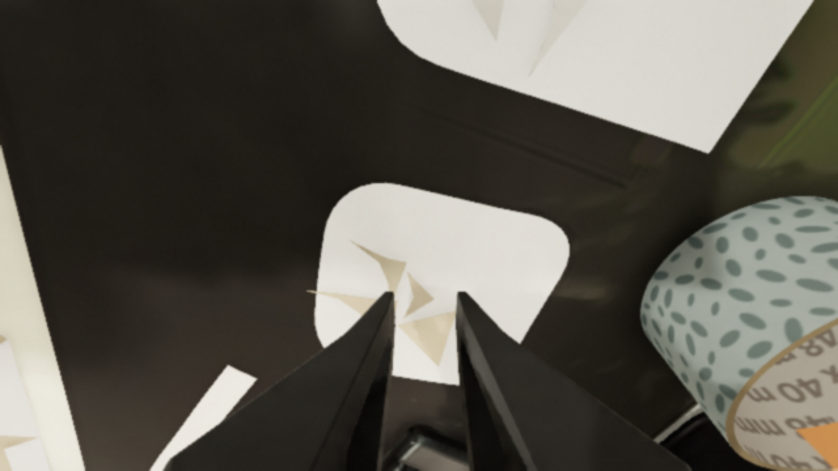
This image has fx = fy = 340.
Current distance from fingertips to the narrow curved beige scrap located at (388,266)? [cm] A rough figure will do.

2

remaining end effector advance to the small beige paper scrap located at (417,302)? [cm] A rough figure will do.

1

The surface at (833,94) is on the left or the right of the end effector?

right

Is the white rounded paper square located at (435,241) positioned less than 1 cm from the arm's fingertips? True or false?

False

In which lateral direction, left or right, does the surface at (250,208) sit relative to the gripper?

left

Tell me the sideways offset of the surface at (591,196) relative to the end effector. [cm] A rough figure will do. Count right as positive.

5

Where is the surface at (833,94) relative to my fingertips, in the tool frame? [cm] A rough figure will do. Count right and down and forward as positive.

(11, -7, 1)

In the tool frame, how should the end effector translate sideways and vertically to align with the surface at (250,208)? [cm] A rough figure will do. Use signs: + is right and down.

(-6, -3)

